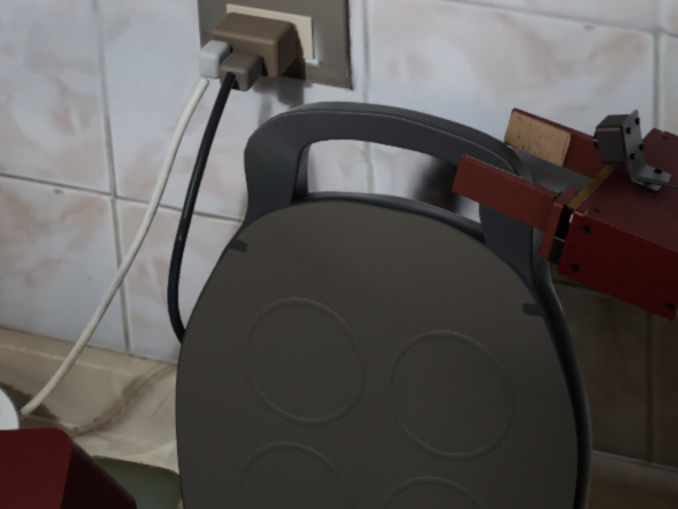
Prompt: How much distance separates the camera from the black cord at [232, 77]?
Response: ~2.00 meters.

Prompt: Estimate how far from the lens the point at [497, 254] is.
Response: ~1.85 meters.

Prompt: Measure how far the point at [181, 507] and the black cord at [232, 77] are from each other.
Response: ~0.36 meters.

